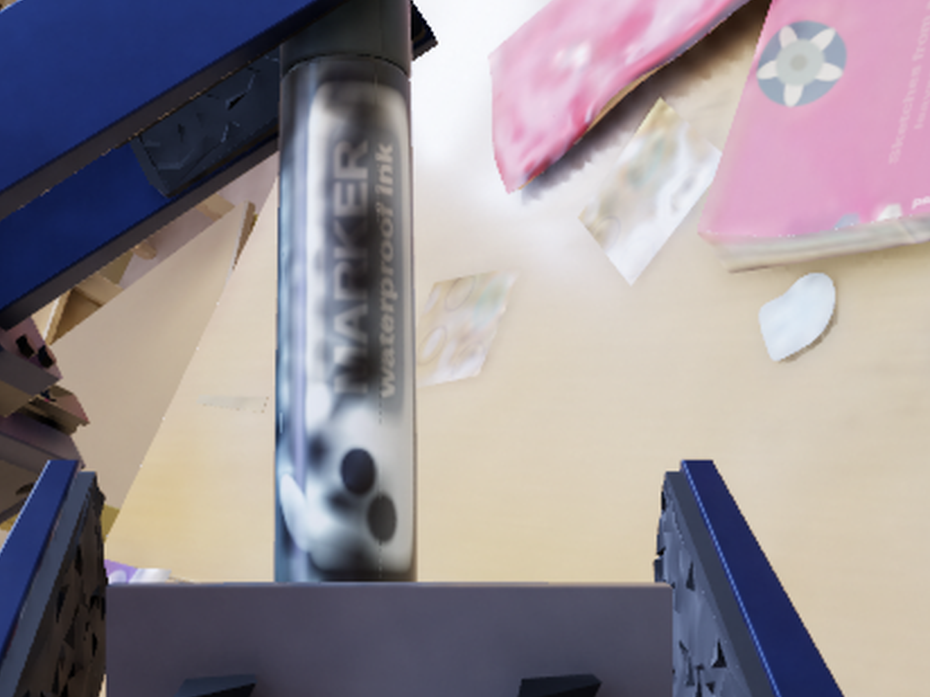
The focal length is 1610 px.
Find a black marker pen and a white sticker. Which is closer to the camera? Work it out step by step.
Black marker pen: pixel (339, 210), depth: about 23.2 cm
White sticker: pixel (804, 301), depth: about 61.6 cm
Comparison: 23.2 < 61.6
Closer: black marker pen
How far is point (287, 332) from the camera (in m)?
0.232
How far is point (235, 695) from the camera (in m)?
0.074
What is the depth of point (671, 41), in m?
0.752
